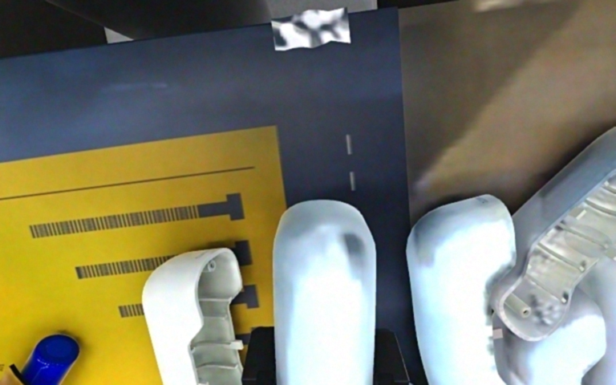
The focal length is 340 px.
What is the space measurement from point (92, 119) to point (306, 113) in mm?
90

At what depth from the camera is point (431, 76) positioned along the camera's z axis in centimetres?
13.9

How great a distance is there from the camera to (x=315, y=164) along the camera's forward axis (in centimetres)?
14.6

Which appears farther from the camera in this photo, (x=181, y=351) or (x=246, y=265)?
(x=246, y=265)

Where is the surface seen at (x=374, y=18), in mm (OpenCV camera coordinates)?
(26, -68, 133)

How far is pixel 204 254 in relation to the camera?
13.0cm

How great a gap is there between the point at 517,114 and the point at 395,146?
5.2 centimetres

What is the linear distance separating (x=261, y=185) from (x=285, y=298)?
70 mm

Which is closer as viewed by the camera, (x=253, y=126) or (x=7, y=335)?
(x=253, y=126)

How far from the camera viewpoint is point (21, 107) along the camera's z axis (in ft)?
0.461

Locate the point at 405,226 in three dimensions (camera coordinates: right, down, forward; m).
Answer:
(0.044, 0.015, 0.152)

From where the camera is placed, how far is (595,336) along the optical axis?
5.14 inches

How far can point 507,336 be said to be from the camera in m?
0.140

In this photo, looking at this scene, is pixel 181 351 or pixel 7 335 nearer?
pixel 181 351

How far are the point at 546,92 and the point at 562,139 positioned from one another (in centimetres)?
2.1

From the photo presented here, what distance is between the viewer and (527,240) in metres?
0.128

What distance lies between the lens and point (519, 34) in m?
0.135
